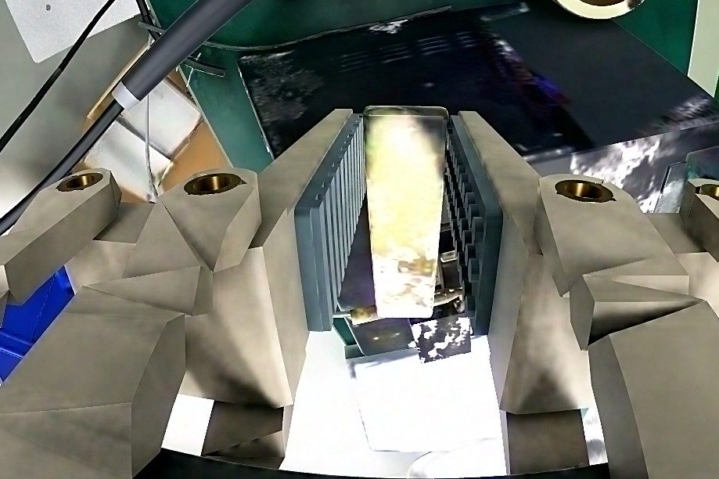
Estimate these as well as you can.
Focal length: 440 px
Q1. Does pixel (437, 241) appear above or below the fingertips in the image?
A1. In the image, pixel (437, 241) is below the fingertips.

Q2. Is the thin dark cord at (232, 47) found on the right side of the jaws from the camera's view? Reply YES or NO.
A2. NO

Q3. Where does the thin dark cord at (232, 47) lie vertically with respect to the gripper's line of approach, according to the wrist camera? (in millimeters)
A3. Looks like 20 millimeters up.

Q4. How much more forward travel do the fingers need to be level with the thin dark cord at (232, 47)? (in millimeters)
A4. 184 millimeters.

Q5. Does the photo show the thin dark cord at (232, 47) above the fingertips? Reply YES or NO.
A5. YES.

